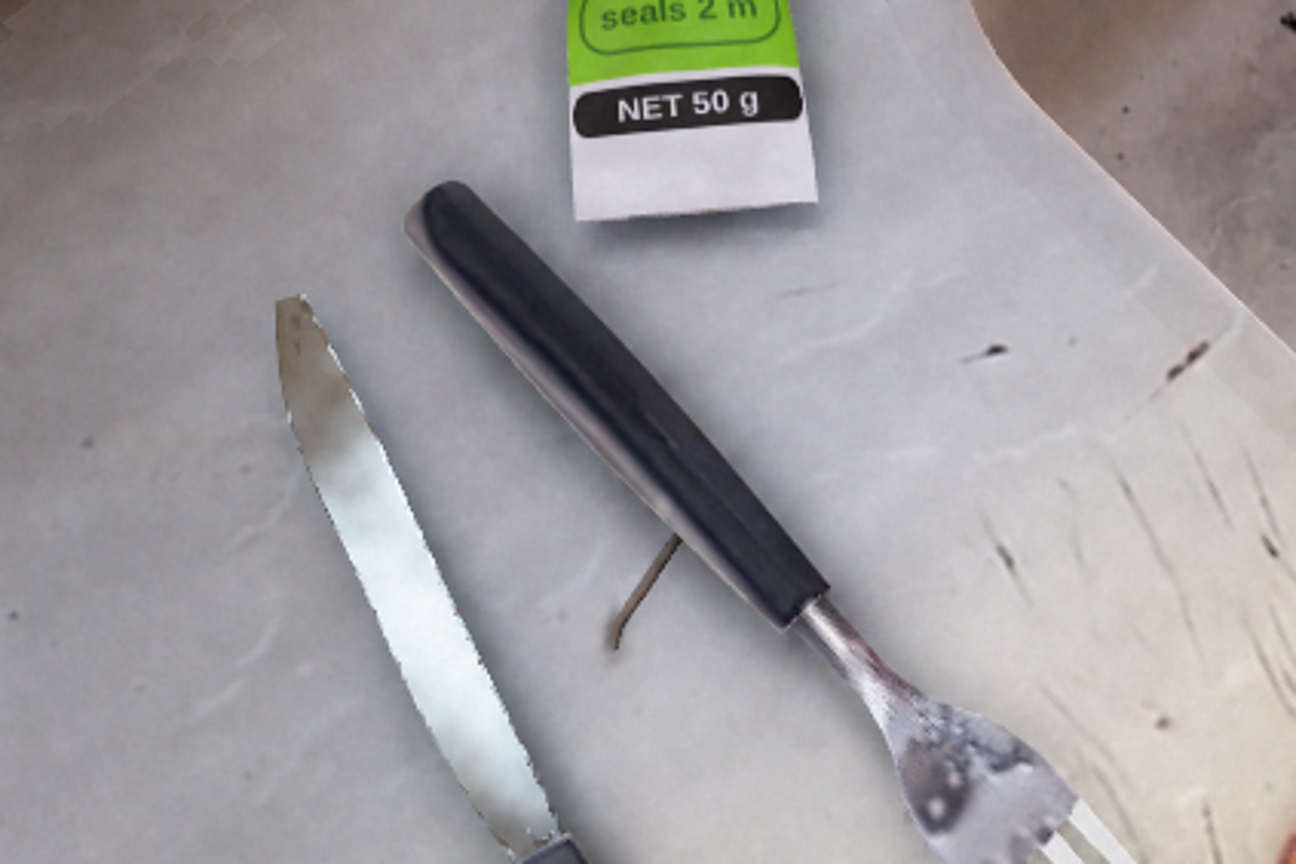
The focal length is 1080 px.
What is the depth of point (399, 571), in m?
0.158
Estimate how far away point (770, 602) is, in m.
0.154
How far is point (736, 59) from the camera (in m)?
0.168
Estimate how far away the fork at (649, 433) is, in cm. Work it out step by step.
Actual span ≈ 13.3 cm
Edge pixels: (428, 190), (1032, 854)
Span in pixels = √((1032 − 428)² + (854 − 190)²) = 898 px
Distance from the camera = focal length × actual span ÷ span in pixels = 1080 × 13.3 ÷ 898 = 16.0 cm
